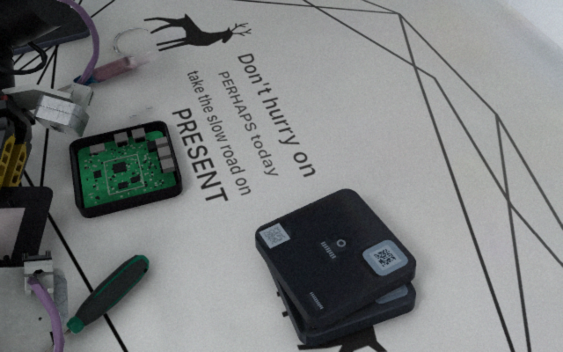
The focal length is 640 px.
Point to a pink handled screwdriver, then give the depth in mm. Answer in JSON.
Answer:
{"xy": [109, 67], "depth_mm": 810}

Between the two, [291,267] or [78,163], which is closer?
[291,267]

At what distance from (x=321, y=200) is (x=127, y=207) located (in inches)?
8.06

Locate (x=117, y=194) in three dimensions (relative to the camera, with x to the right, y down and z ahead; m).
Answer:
(-0.171, 0.020, 0.665)

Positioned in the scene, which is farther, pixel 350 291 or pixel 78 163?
pixel 78 163

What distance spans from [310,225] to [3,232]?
0.286 metres

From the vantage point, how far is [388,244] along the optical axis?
0.564 metres

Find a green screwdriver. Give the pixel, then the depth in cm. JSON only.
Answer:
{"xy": [113, 285], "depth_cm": 57.2}

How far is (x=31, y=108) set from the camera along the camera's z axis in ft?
2.171

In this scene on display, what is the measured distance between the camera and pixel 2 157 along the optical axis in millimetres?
602

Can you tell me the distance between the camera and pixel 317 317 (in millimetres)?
517

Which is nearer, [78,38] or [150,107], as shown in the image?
[150,107]

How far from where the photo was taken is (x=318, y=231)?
1.894ft

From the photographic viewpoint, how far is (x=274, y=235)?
0.577 metres

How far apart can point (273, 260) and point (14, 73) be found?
314mm

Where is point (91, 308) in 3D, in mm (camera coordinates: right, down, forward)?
(-167, 116, 561)

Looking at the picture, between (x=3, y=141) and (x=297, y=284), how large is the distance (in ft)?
1.007

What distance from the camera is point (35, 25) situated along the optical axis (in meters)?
0.604

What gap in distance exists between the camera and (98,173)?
0.686 meters
